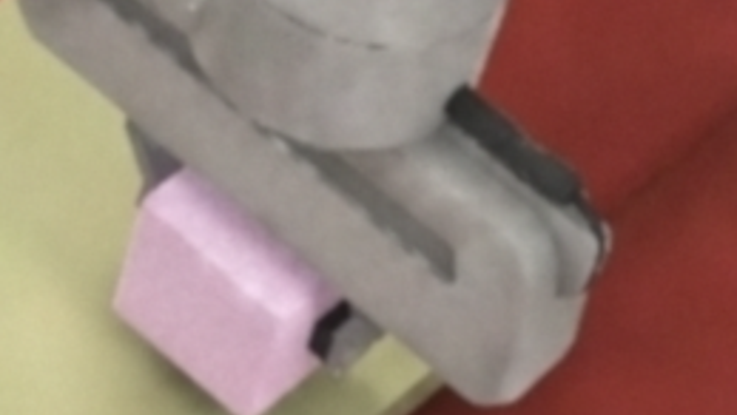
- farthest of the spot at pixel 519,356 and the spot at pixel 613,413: spot at pixel 613,413
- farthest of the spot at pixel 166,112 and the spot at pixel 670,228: spot at pixel 670,228
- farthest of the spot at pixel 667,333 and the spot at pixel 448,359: spot at pixel 667,333
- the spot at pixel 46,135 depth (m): 1.26
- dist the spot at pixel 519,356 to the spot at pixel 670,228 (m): 0.23
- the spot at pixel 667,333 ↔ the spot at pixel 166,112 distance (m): 0.23
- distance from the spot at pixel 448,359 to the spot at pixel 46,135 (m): 0.20
